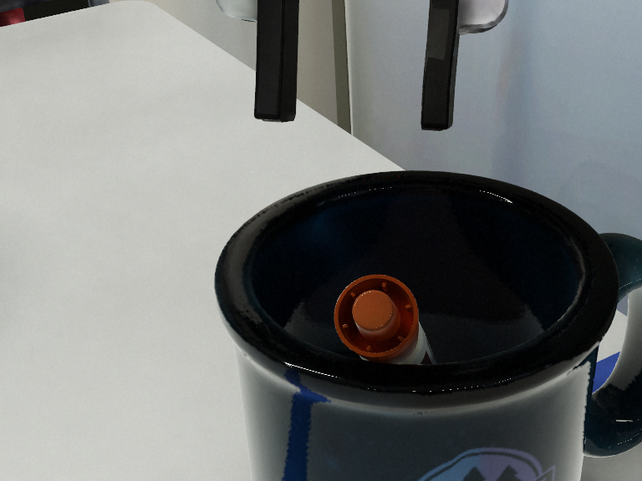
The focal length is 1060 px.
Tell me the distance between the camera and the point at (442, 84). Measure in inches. About 10.5 in
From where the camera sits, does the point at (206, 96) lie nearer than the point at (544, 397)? No
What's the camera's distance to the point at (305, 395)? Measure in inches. About 9.6 in
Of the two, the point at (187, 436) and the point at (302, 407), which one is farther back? The point at (187, 436)
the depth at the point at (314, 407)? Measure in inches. About 9.7 in
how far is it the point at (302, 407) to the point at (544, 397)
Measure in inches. About 2.2 in
